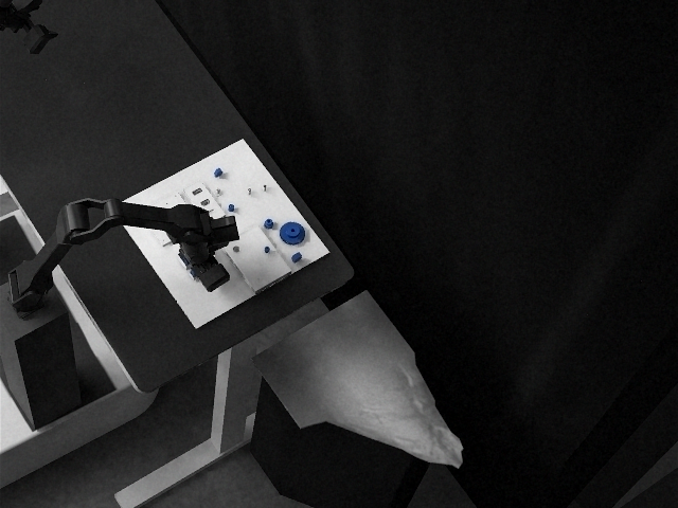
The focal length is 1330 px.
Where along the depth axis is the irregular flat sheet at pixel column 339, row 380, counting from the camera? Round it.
3.3 m
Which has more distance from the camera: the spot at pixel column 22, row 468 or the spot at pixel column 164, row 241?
The spot at pixel column 22, row 468
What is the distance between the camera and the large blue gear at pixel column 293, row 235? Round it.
3.2 m
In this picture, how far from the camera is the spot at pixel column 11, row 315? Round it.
3.1 m
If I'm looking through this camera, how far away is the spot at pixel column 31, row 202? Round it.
3.2 m
